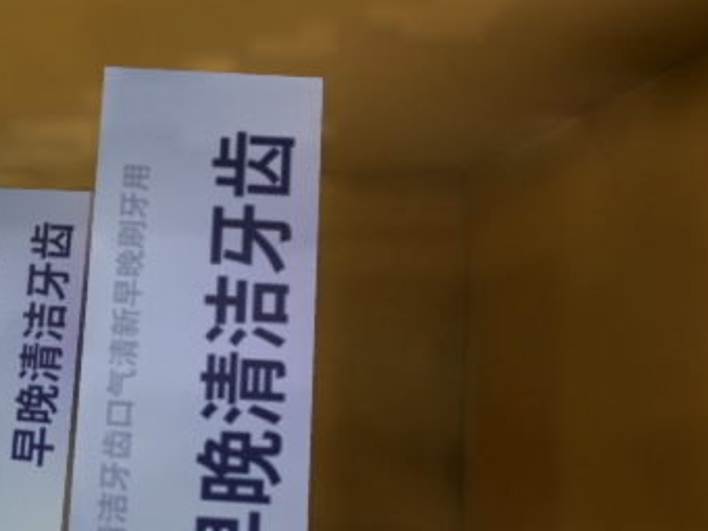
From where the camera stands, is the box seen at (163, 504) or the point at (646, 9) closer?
The box seen at (163, 504) sits closer.

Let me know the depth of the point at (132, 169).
Looks like 129 mm.

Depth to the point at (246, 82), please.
Approximately 137 mm.

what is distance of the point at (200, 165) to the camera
Looks like 132 mm.

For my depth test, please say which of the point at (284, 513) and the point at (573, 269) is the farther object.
The point at (573, 269) is deeper.

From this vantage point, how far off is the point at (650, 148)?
232 mm from the camera.

